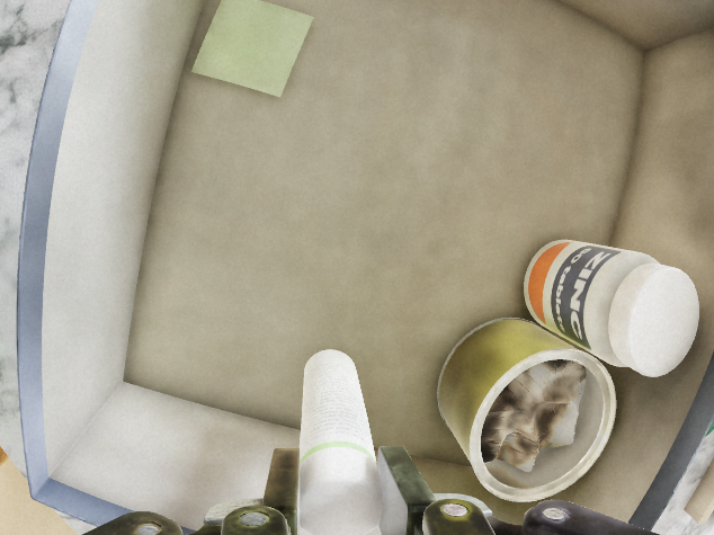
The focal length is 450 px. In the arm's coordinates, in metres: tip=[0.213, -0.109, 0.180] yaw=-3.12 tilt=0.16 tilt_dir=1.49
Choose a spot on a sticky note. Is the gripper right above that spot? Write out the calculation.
Sticky note: at (261, 58)
Where the gripper would land: (326, 373)
Error right in the picture ~ -0.032 m
Error up in the picture ~ 0.156 m
Picture right, in the arm's axes = (cos(yaw), sin(yaw)) = (cos(-3.12), sin(-3.12)) = (-1.000, -0.022)
Picture up, in the arm's axes = (-sin(yaw), cos(yaw)) = (0.022, -1.000)
Move = error right * picture right + error up * picture up = -0.032 * (-1.000, -0.022) + 0.156 * (0.022, -1.000) = (0.035, -0.155) m
Target = tip + move = (0.213, -0.109) + (0.035, -0.155) = (0.248, -0.264) m
Length of the move = sqrt(0.035**2 + (-0.155)**2) = 0.159 m
Lined up (within 0.02 m)? 0.159 >= 0.02, so no
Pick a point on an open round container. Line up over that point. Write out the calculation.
Open round container: at (498, 409)
Where the gripper would land: (326, 373)
Error right in the picture ~ 0.090 m
Error up in the picture ~ -0.022 m
Picture right, in the arm's axes = (cos(yaw), sin(yaw)) = (cos(-3.12), sin(-3.12)) = (-1.000, -0.022)
Picture up, in the arm's axes = (-sin(yaw), cos(yaw)) = (0.022, -1.000)
Move = error right * picture right + error up * picture up = 0.090 * (-1.000, -0.022) + (-0.022) * (0.022, -1.000) = (-0.090, 0.020) m
Target = tip + move = (0.213, -0.109) + (-0.090, 0.020) = (0.123, -0.089) m
Length of the move = sqrt((-0.090)**2 + 0.020**2) = 0.092 m
Lined up before moving (within 0.02 m)? 0.092 >= 0.02, so no
